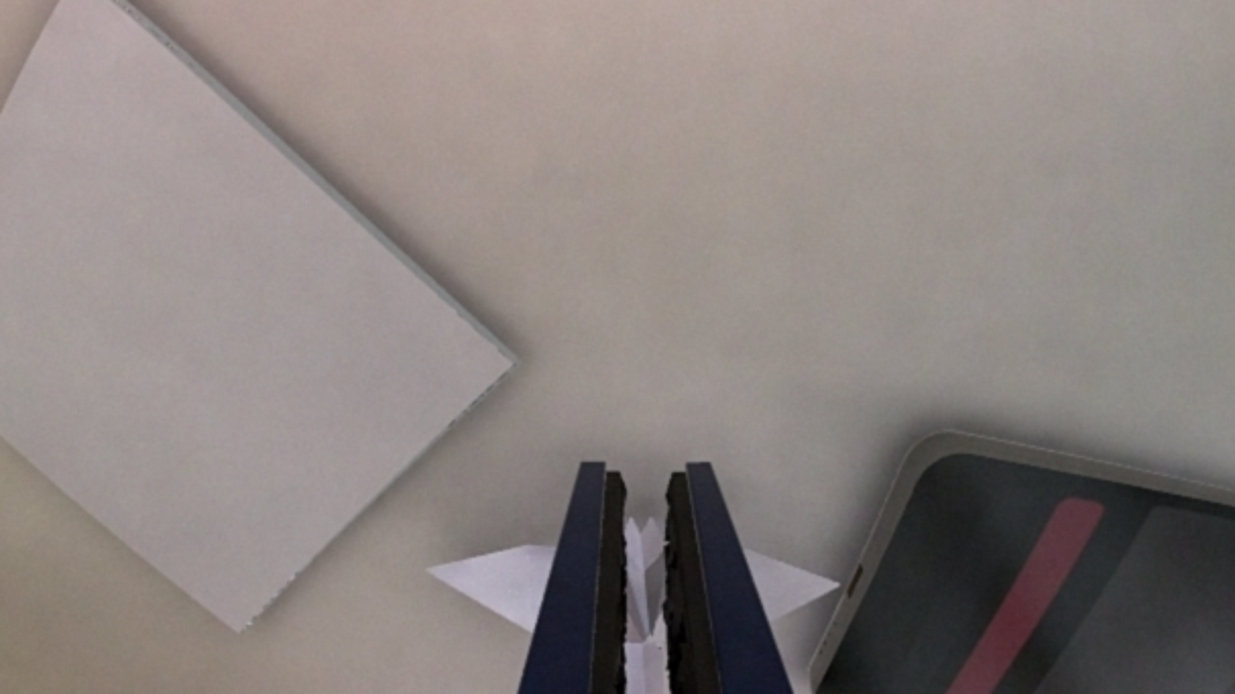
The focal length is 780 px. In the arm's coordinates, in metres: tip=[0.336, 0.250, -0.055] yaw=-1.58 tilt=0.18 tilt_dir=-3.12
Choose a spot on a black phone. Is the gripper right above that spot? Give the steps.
Black phone: at (1150, 609)
Where the gripper would land: (641, 431)
Error right in the image ~ 0.125 m
Error up in the image ~ -0.045 m
Image right, in the arm's axes = (cos(yaw), sin(yaw)) = (cos(-1.58), sin(-1.58)) = (-0.009, -1.000)
Image up, in the arm's axes = (-sin(yaw), cos(yaw)) = (1.000, -0.009)
Move = error right * image right + error up * image up = 0.125 * (-0.009, -1.000) + (-0.045) * (1.000, -0.009) = (-0.046, -0.125) m
New position = tip + move = (0.336, 0.250) + (-0.046, -0.125) = (0.290, 0.125) m
Distance to move = sqrt((-0.046)**2 + (-0.125)**2) = 0.133 m
Lined up (within 0.02 m)? 0.133 >= 0.02, so no
